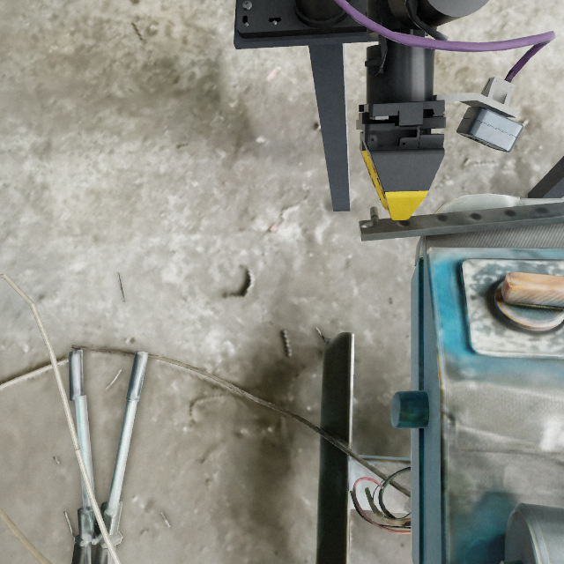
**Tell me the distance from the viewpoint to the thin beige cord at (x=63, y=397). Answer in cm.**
56.5 cm.

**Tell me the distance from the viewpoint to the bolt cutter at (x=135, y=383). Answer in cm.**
125.0 cm.

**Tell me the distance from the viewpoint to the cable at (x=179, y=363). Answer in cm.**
126.6 cm.

